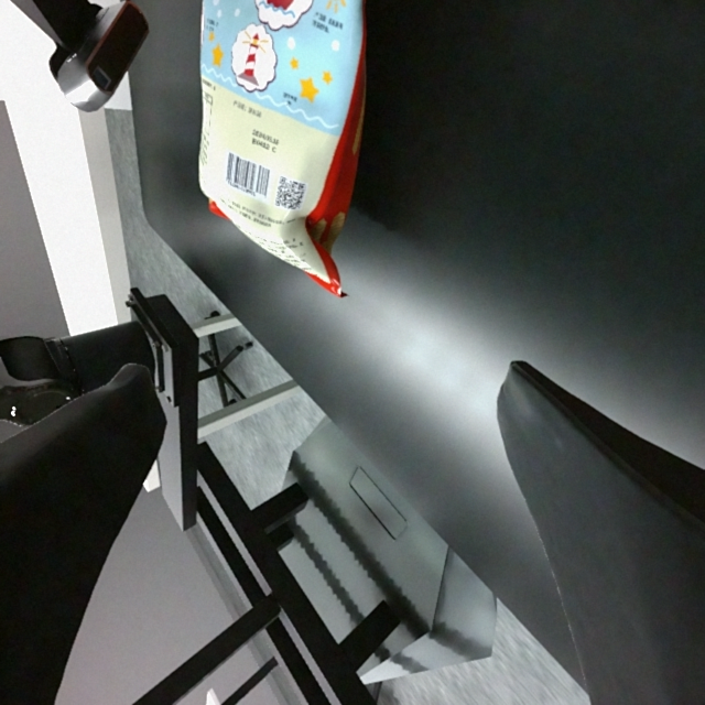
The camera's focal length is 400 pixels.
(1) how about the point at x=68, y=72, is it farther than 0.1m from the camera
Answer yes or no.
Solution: Yes.
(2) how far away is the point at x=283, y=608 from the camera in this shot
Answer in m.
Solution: 0.582m.
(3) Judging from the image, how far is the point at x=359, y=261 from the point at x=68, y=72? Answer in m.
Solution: 0.205m.
